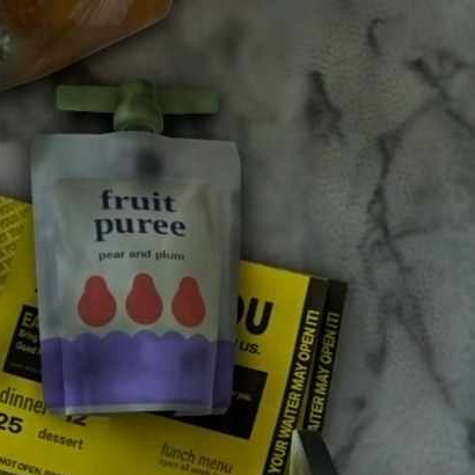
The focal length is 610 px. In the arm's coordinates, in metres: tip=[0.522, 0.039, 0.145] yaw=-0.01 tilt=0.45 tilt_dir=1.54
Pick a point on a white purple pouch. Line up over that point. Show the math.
White purple pouch: at (104, 286)
Going straight down, the gripper lands at: (140, 425)
Error right in the picture ≈ -0.011 m
Error up in the picture ≈ 0.050 m
Picture right, in the arm's axes = (cos(yaw), sin(yaw)) = (cos(-0.01), sin(-0.01)) = (1.000, -0.010)
Picture up, in the arm's axes = (-sin(yaw), cos(yaw)) = (0.010, 1.000)
Move = error right * picture right + error up * picture up = -0.011 * (1.000, -0.010) + 0.050 * (0.010, 1.000) = (-0.010, 0.050) m
Target = tip + move = (0.522, 0.039) + (-0.010, 0.050) = (0.512, 0.089) m
Length of the move = sqrt((-0.010)^2 + 0.050^2) = 0.051 m
Lined up before the move (within 0.02 m)? 0.051 >= 0.02, so no
